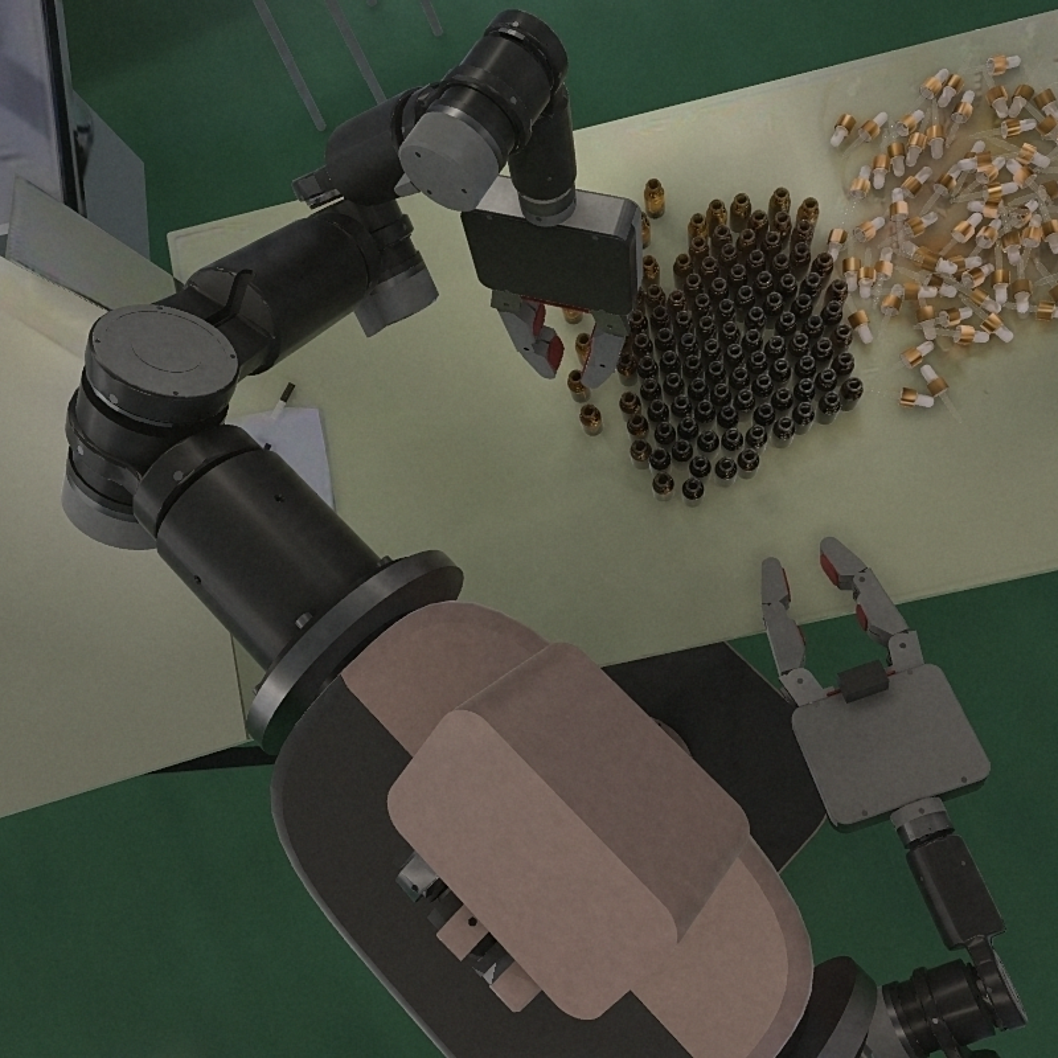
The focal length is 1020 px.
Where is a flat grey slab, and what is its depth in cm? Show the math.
Pixel: (48, 241)
Endpoints: (61, 288), (100, 228)
Span in the image = sqrt((100 - 61)^2 + (288 - 228)^2) = 72 px
Real span ≈ 8.4 cm
Distance from the camera = focal length * real span / span in the image = 1020 * 8.4 / 72 = 119.0 cm
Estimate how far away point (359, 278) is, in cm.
79.4
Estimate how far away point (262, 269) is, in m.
0.71
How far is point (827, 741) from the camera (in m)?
0.92
